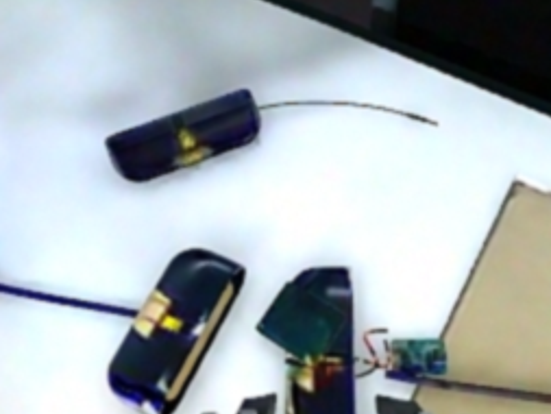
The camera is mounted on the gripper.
the point at x=543, y=49 distance from viewpoint: 34.9cm
the point at x=25, y=107 depth: 33.7cm
nearest to cam (the point at x=386, y=127|the point at x=454, y=399): The point at x=454, y=399
lens-to-point at x=242, y=347 distance: 24.5cm
viewer distance to the point at x=153, y=107: 33.0cm
viewer distance to the point at x=262, y=310: 25.5cm
distance from the point at x=454, y=399 to the point at x=543, y=49: 27.0cm
